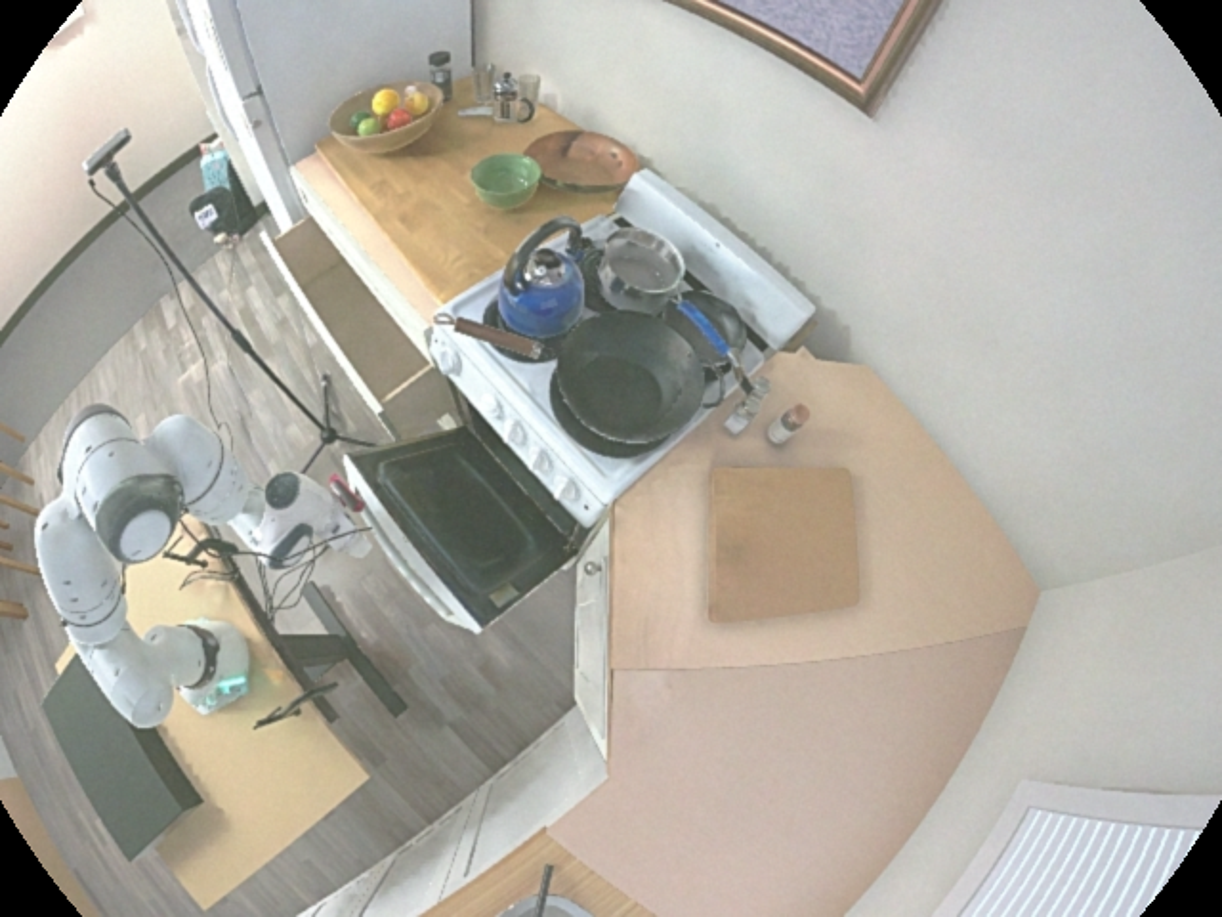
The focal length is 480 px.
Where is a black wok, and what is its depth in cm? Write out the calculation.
Position in the image: (608, 371)
Opposite edges: (575, 326), (684, 425)
Size in the image = √((684 - 575)² + (425 - 326)²) = 147 px
Real size ≈ 24.3 cm
Depth = focal length × real size / size in the image = 480 × 24.3 / 147 = 79.3 cm
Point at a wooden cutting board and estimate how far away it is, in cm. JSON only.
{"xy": [768, 528], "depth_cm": 80.1}
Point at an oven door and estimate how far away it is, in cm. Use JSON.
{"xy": [512, 539], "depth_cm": 116.2}
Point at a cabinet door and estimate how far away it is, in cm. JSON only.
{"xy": [579, 621], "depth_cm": 142.4}
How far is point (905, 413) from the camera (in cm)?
97.8
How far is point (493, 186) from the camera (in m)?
1.008
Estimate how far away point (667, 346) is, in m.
0.827
